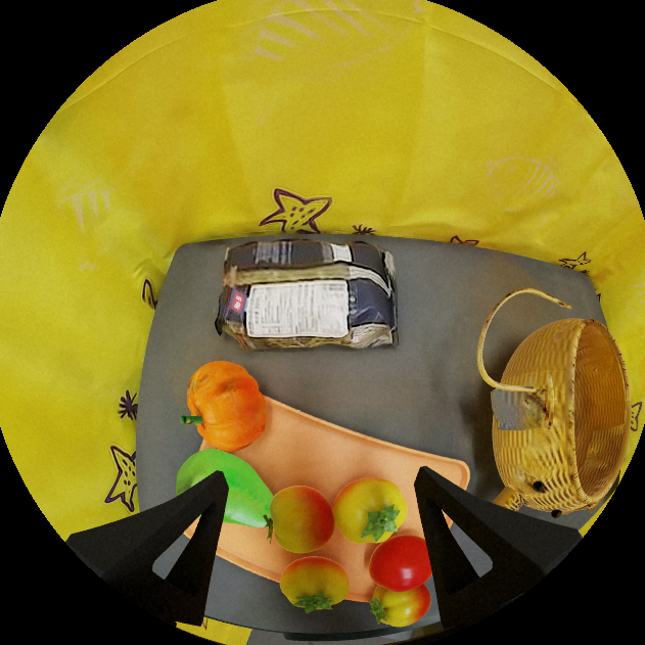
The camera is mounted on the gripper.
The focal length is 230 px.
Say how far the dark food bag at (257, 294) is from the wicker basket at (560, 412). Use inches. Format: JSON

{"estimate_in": 12}

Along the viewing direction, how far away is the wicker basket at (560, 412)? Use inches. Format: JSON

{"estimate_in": 4}

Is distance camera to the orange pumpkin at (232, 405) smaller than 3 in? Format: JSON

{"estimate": false}

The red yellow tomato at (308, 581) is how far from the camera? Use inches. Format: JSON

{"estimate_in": 5}

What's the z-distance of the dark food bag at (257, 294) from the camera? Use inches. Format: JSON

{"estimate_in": 9}

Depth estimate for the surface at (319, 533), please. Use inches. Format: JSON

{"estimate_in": 5}

